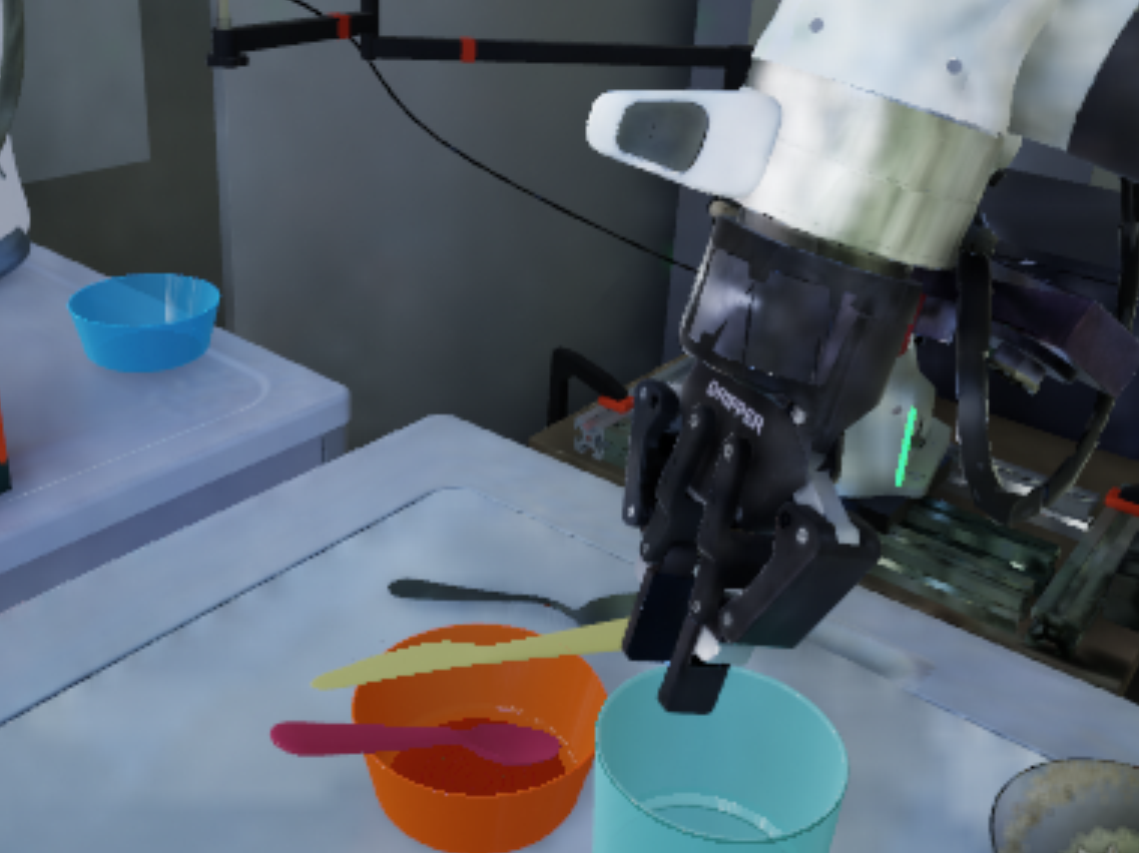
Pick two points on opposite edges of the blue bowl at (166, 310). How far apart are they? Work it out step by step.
Real size ≈ 10.4 cm
Opposite edges: (75, 322), (213, 322)
Apparent size = 213 - 75 = 138 px
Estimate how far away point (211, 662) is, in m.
0.640
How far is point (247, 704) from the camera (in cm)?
61.2
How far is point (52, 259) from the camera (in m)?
1.184
